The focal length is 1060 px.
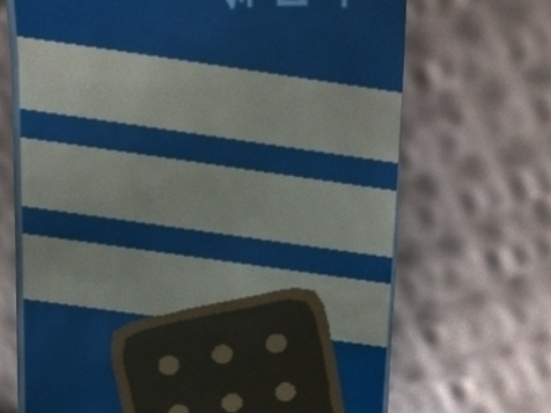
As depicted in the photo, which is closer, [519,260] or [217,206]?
[217,206]

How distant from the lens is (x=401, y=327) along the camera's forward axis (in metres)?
0.194

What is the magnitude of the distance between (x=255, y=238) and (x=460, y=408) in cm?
8.0

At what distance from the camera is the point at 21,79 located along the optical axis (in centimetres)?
12.9

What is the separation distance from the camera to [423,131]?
7.16 inches

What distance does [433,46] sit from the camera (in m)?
0.177

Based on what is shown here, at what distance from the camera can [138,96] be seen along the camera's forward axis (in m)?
0.130

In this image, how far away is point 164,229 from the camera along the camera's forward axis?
0.134m

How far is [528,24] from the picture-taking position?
0.573ft

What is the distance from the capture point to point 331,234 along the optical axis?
13.5 cm

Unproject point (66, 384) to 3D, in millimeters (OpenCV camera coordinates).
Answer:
(-28, 24, 138)

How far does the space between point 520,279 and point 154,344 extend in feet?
0.256

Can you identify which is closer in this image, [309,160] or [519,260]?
[309,160]

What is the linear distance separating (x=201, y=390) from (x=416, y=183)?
0.064 meters

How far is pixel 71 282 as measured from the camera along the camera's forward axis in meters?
0.134

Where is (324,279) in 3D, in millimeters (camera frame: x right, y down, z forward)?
(6, 9, 136)

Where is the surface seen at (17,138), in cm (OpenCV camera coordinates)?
(-3.2, -0.8, 13.0)

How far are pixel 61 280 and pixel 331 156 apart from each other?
0.124 feet

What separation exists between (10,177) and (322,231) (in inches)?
3.20

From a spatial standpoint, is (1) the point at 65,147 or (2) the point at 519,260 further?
(2) the point at 519,260
